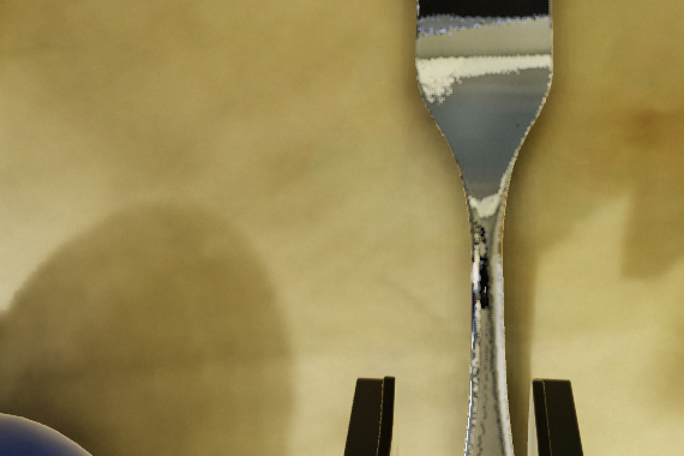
**Question:** Does the end effector have to travel left to line up with the spot at pixel x=616, y=45? Return a boolean.
**Answer:** false

**Question:** how far is the spot at pixel x=391, y=10 off the gripper centerline, left or right? Answer in cm.
**Answer:** 1.4cm to the left

**Question:** The spot at pixel x=222, y=276 within 3cm of the fingers' ends? Return a boolean.
**Answer:** false

**Question:** Distance from the jaw tips to the spot at pixel x=616, y=45 along the approach axis? Answer in cm.
**Answer:** 5.0cm

